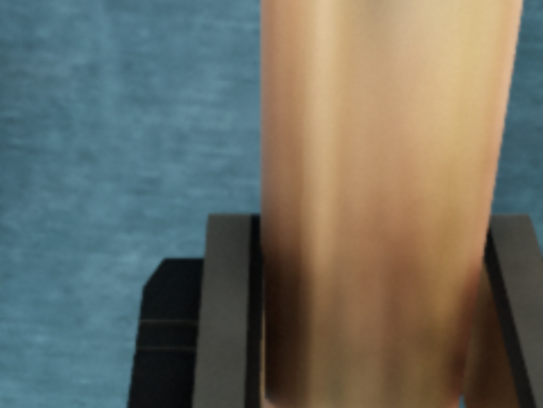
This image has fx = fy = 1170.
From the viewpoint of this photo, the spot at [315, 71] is 4.2 inches away.
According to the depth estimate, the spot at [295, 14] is 4.1 inches from the camera.
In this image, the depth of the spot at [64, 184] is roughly 9.9 inches.
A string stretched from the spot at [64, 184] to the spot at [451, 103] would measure 6.1 inches.
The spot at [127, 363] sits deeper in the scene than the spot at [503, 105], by 6.8 inches.
